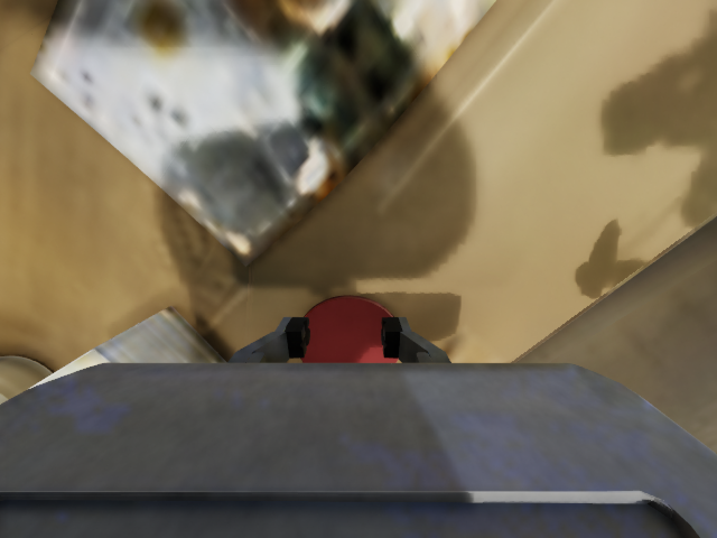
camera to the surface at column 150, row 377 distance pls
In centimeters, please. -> The distance between the camera and the surface at column 150, row 377 comes out to 7.1 centimetres.
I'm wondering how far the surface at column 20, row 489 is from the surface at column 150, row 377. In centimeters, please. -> Straight-line distance, the surface at column 150, row 377 to the surface at column 20, row 489: 2.9 centimetres.
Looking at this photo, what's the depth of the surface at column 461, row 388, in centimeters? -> In camera coordinates, the surface at column 461, row 388 has a depth of 6.8 centimetres.
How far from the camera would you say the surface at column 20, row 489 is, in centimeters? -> The surface at column 20, row 489 sits 4.5 centimetres from the camera.
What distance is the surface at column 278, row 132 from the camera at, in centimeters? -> The estimated depth of the surface at column 278, row 132 from the camera is 12.6 centimetres.
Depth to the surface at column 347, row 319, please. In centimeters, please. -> Seen from the camera, the surface at column 347, row 319 lies at a depth of 16.6 centimetres.
